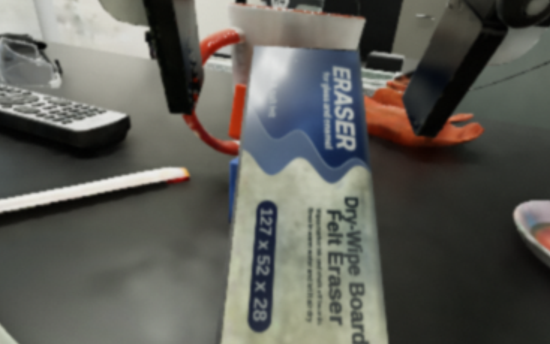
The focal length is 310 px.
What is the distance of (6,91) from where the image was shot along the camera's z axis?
28.8 centimetres

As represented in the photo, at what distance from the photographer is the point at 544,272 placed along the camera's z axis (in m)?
0.162

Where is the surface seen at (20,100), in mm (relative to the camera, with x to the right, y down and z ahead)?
(-212, -59, 269)

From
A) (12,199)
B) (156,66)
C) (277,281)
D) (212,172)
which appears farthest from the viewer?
(156,66)

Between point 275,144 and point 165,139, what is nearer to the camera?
point 275,144

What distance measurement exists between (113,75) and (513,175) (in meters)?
0.516

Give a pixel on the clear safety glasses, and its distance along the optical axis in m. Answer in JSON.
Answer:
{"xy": [29, 71], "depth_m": 0.373}

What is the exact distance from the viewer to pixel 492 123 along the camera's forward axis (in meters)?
0.422

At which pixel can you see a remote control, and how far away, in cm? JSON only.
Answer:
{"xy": [105, 126], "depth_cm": 24.1}

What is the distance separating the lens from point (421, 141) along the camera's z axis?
0.901 ft

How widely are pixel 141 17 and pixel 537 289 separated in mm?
205

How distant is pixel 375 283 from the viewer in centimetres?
9.8

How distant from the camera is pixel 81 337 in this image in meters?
0.114

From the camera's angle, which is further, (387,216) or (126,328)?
(387,216)

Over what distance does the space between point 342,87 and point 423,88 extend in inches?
1.66

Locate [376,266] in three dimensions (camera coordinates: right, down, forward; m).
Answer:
(0.034, 0.031, 0.100)

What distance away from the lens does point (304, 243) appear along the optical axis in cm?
10.4

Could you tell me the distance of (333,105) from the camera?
130 mm

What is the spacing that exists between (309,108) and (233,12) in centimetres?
9.7
